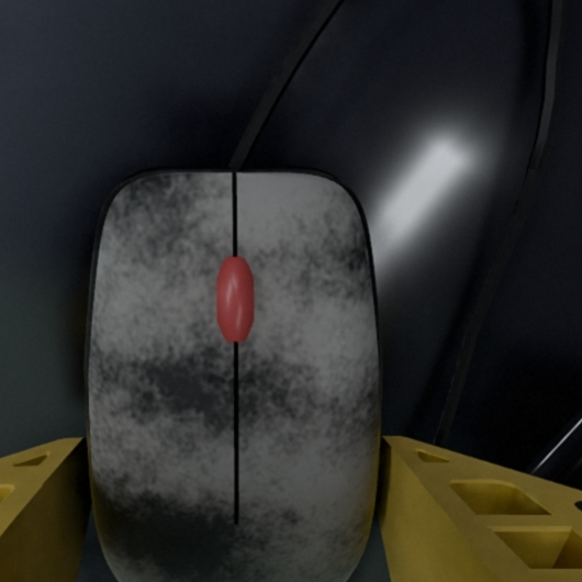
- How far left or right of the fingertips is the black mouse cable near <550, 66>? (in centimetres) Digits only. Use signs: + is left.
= -5.9
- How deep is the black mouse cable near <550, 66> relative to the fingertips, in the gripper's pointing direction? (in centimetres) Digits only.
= 2.3
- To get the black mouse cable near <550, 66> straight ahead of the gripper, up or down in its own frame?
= up
